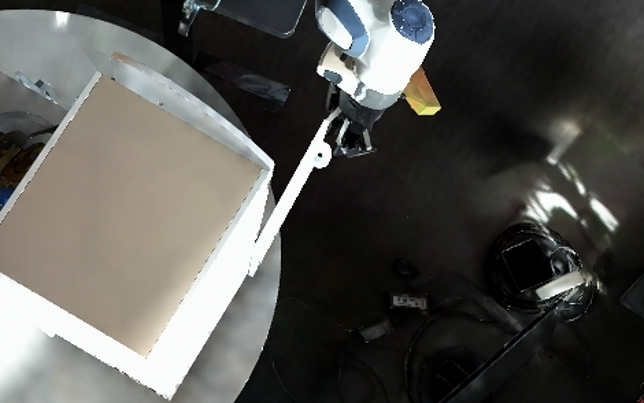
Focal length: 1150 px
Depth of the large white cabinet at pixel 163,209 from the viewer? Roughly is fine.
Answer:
Looks like 1.4 m.
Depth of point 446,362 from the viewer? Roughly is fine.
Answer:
Looks like 3.0 m.
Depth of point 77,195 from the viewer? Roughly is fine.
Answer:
Looks like 1.4 m.
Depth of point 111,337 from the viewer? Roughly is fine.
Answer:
Looks like 1.4 m.
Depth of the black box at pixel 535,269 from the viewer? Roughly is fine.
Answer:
Looks like 3.1 m.
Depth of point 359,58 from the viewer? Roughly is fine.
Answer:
Looks like 1.7 m.
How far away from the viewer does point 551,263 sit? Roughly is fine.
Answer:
Looks like 3.1 m.
